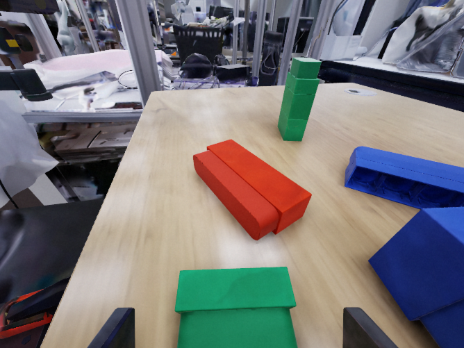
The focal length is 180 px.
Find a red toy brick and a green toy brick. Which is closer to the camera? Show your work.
Red toy brick: at (245, 172), depth ≈ 17.9 cm
Green toy brick: at (212, 336), depth ≈ 8.4 cm
Depths: 8.4 < 17.9
Closer to the camera: green toy brick
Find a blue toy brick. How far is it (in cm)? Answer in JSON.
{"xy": [428, 166], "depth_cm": 19.3}
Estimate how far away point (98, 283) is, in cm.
12.7
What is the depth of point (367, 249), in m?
0.148
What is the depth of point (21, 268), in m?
0.206
